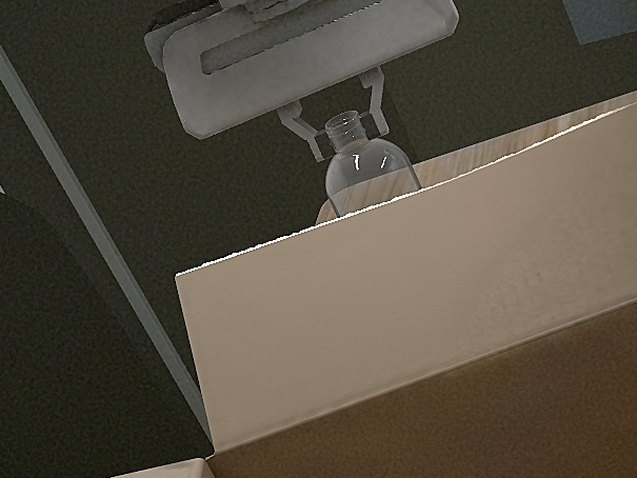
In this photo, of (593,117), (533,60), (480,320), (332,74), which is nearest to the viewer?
(480,320)

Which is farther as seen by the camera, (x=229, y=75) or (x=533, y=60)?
(x=533, y=60)

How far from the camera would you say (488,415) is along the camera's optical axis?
33.13 inches

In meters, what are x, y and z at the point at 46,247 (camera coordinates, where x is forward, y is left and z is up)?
(2.606, 0.414, -0.014)

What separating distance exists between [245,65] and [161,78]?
1571 millimetres

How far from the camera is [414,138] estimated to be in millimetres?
2692

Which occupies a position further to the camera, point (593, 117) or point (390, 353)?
point (593, 117)

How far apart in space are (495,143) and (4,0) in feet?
4.721

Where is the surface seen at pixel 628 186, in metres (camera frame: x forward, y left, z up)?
(0.840, -0.153, 0.026)

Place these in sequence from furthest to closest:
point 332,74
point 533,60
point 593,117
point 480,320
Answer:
1. point 533,60
2. point 593,117
3. point 332,74
4. point 480,320

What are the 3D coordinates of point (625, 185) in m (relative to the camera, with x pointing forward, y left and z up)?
(0.841, -0.152, 0.026)

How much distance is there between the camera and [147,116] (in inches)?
107.60

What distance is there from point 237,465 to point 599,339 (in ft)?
0.625

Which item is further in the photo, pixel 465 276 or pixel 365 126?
pixel 365 126

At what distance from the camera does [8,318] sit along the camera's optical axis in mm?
2431

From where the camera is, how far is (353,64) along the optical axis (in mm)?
1140

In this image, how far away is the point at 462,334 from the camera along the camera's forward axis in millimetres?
837

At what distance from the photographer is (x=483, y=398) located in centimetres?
83.8

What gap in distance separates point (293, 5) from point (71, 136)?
5.553 ft

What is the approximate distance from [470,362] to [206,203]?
6.504ft

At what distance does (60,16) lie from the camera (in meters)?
2.674

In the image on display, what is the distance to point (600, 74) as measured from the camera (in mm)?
2598

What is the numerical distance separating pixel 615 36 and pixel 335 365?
5.933 ft
